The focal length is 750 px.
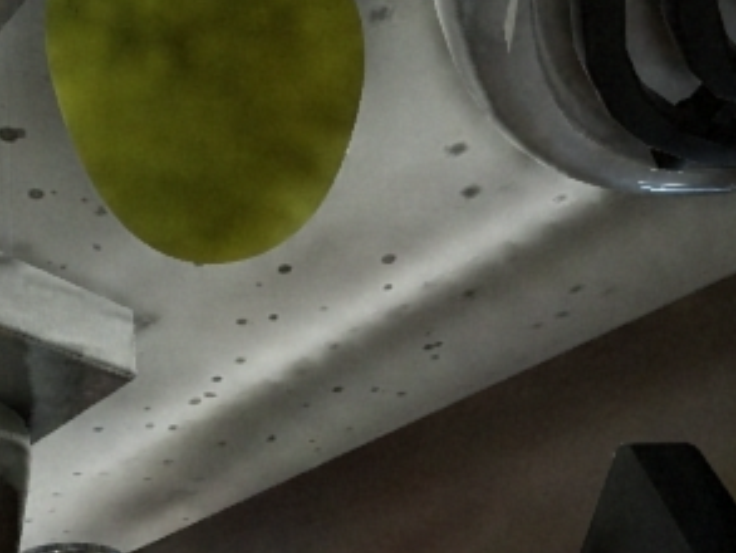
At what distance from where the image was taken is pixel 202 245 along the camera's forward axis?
0.314 feet

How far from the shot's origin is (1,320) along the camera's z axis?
134 millimetres

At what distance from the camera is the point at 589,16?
0.11 m

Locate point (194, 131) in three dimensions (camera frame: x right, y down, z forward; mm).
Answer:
(-19, -15, 82)

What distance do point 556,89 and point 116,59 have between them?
0.07 metres

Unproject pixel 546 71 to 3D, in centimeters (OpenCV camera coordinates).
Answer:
(2.6, -3.0, 12.3)

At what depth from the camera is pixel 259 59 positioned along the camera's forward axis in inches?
3.18

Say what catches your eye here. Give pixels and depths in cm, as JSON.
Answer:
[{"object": "yellow lemon", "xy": [151, 43], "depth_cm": 7.8}]

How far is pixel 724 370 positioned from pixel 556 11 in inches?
4.70

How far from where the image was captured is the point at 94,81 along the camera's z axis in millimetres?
81

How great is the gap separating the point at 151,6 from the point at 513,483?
0.18 metres

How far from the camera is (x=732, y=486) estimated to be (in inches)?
7.45

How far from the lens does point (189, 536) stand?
11.20 inches

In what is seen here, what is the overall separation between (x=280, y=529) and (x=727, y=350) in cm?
15.2

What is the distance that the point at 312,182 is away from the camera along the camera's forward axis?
0.316 ft
